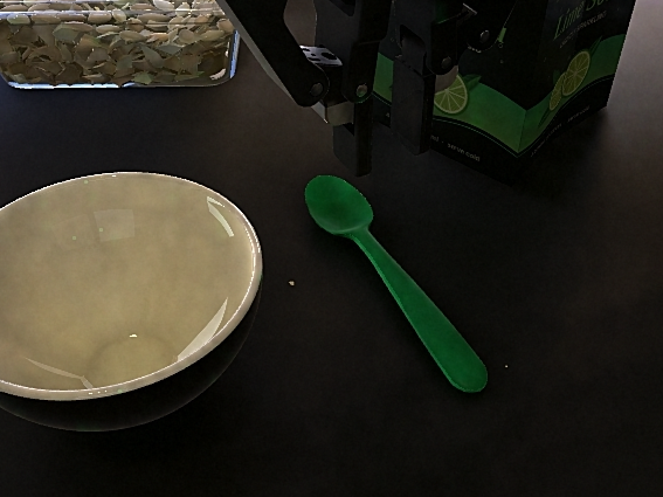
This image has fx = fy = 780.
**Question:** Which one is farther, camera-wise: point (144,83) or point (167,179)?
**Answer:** Point (144,83)

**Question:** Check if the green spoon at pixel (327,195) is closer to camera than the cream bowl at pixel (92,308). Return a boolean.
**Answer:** False

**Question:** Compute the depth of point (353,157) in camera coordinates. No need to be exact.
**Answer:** 12 in

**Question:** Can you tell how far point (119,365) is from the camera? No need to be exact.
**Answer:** 13 in

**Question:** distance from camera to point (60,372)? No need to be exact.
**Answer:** 12 in

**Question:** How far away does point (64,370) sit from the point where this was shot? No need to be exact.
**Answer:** 12 in

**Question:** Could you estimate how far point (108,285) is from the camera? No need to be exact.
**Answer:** 13 in

